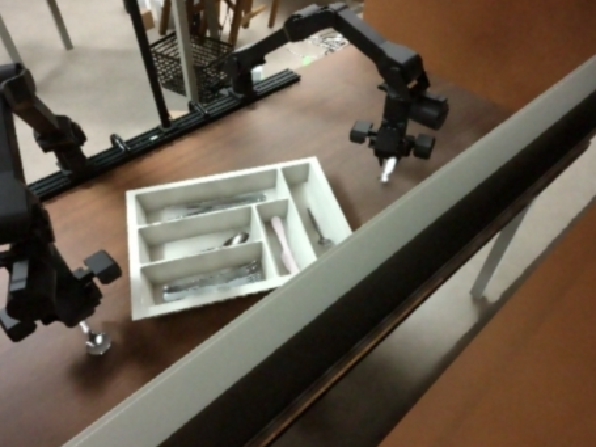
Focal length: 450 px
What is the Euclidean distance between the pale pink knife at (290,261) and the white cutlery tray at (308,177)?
About 0.252 m.

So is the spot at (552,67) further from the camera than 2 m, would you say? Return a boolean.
False

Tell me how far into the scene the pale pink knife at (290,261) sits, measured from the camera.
About 0.905 m.

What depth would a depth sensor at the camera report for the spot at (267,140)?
About 1.187 m.

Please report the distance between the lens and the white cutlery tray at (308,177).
About 1.069 m.

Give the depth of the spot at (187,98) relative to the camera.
About 2.586 m.

